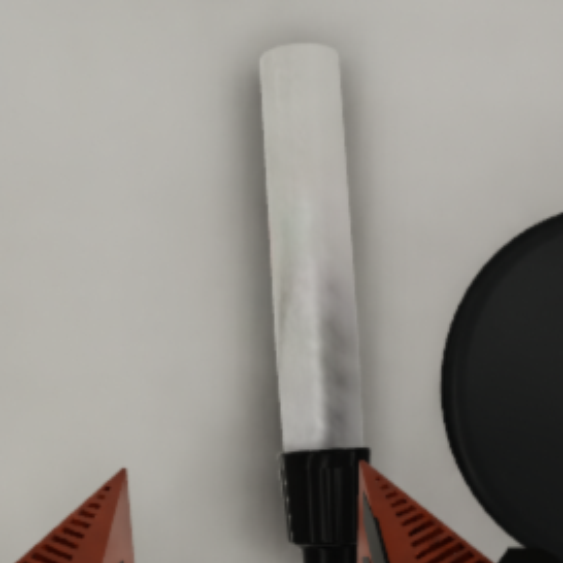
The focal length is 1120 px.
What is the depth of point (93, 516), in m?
0.182
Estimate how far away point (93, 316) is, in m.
0.258
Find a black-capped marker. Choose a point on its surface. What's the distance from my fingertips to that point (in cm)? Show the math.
Where the fingertips would meet: pixel (244, 538), depth ≈ 19.8 cm
Black-capped marker: pixel (310, 126), depth ≈ 24.6 cm
Forward = object depth - fingertip depth = 24.6 - 19.8 = 4.8 cm
Right of the fingertips ≈ 1.3 cm
Down from the fingertips ≈ -8.4 cm
Straight-line distance = sqrt(forward^2 + right^2 + down^2) = sqrt(4.8^2 + 1.3^2 + (-8.4)^2) = 9.8 cm
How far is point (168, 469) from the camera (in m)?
0.258
